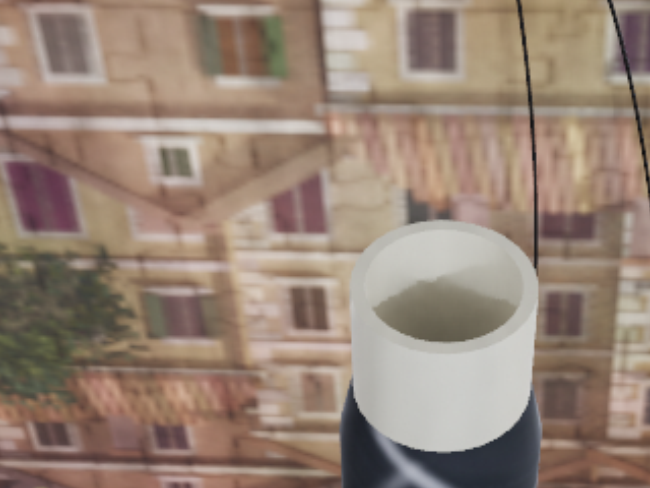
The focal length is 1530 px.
Calculate the distance from point column 120, row 135 to the black thread spool @ column 456, row 295. Report lengths in meters.
Answer:
0.071 m
depth check: the black thread spool @ column 456, row 295 beyond point column 120, row 135? Reply YES or NO.
Answer:
NO
Give me the depth of point column 413, row 464. Report lengths in meters.
Answer:
0.097 m
Can you tell how far point column 569, row 102 is from the camera in meters?
Answer:
0.155 m
How far does the camera sit from point column 646, row 47 in meters?
Answer:
0.149 m
